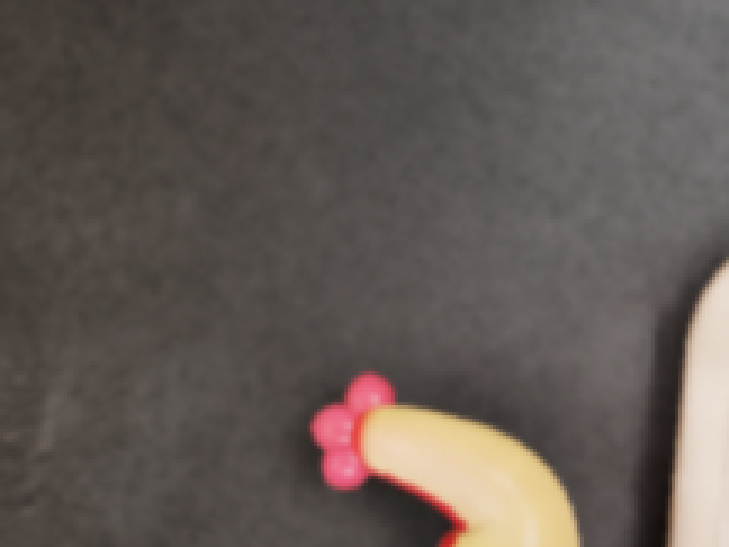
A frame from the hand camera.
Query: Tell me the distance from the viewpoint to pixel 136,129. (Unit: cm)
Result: Roughly 14.2 cm from the viewpoint.
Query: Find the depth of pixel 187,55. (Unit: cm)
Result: That's 14.1 cm.
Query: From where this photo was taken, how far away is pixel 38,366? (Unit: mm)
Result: Approximately 142 mm.
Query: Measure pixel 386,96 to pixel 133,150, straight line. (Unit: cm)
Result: approx 4.6 cm
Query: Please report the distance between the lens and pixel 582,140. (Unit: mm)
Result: The camera is 134 mm from pixel 582,140.
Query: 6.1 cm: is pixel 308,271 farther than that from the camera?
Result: Yes
